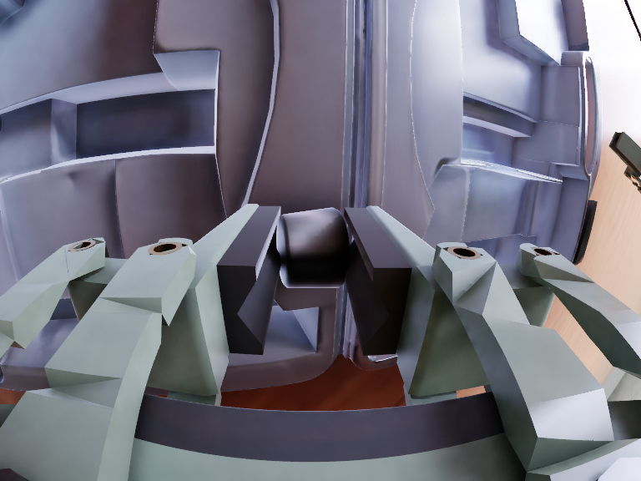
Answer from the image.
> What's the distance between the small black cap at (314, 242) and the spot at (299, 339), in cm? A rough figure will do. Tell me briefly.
Around 8 centimetres.
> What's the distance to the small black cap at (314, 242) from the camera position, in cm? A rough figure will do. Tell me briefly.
9 centimetres, roughly.
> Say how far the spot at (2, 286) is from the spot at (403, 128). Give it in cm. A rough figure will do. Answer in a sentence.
They're about 22 centimetres apart.
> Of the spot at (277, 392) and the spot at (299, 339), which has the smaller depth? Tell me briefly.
the spot at (299, 339)
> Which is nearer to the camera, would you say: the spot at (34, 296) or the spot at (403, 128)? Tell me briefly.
Looks like the spot at (34, 296).
